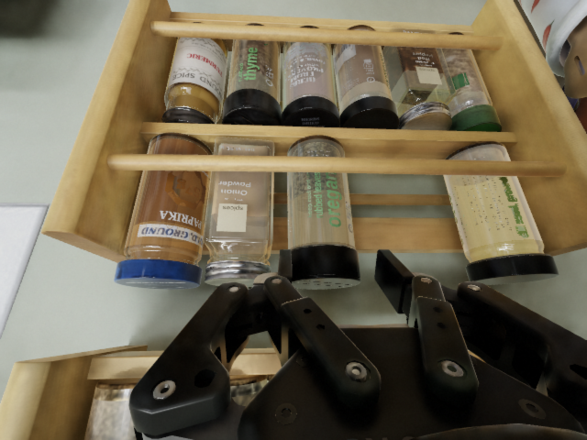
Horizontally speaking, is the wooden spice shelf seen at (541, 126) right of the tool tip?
yes

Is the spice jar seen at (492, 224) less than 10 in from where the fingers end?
yes

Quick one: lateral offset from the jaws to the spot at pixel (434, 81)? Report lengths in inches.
right 3.9

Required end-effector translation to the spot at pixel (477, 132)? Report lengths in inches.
right 4.9, then up 3.2, then forward 2.4

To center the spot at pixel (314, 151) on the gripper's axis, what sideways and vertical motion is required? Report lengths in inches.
left 0.4, then up 2.7

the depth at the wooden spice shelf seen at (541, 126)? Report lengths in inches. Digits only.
7.4

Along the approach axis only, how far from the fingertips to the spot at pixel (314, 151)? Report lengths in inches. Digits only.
1.5

